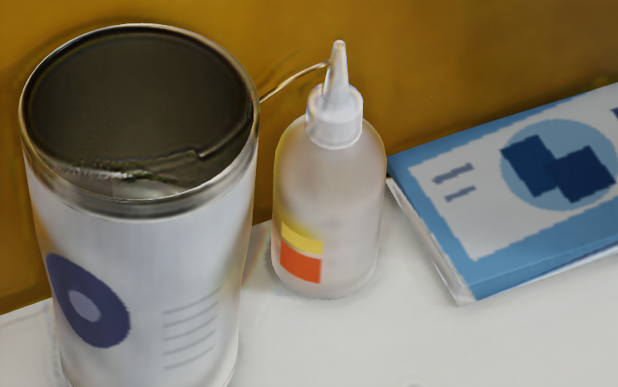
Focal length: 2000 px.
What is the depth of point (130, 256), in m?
0.764
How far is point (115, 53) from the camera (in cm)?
80.2
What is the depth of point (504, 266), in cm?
91.2
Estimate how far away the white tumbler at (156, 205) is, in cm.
77.5
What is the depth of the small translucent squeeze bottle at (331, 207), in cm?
89.1
